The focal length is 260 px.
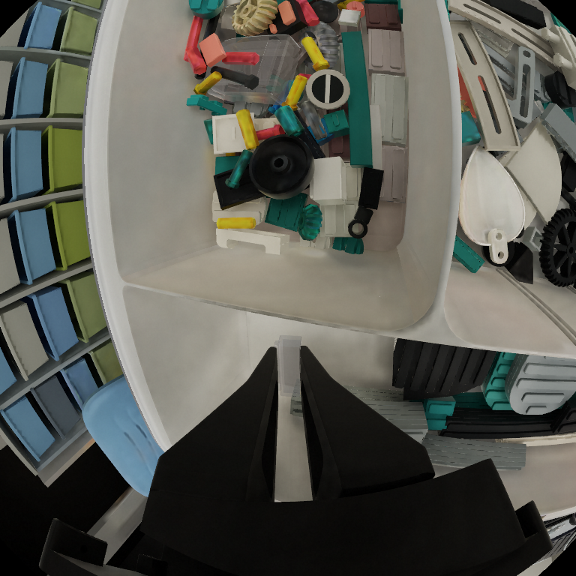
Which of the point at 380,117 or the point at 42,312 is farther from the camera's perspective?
the point at 42,312

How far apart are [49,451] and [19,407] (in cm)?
28.2

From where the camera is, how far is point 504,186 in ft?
0.249

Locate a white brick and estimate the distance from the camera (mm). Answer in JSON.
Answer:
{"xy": [328, 190], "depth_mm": 88}

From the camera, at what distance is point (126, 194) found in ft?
0.233

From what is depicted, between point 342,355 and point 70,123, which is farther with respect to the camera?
point 70,123

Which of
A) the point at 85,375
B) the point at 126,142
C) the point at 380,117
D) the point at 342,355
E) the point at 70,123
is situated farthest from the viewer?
the point at 85,375

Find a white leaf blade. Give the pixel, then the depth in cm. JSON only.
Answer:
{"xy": [490, 205], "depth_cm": 8.2}

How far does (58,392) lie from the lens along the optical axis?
76.2cm

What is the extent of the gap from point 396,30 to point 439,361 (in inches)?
6.01

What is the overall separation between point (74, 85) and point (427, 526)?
148.8cm

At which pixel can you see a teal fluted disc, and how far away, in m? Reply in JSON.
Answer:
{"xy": [306, 223], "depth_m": 0.101}

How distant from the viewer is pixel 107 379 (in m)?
1.046

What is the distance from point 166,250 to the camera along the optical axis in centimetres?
9.2

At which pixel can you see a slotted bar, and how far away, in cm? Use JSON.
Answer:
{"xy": [492, 85], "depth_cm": 5.8}

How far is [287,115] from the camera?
0.079 meters

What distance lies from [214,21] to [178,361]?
152 mm

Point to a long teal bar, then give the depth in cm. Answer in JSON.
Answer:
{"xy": [356, 85], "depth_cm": 7.8}

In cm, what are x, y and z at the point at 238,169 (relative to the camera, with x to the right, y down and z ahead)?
(-1.8, -4.3, 8.9)

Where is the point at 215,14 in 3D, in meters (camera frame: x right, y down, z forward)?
(-0.030, -0.113, 0.063)

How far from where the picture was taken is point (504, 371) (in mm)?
90

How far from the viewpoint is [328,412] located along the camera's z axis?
5.9 cm
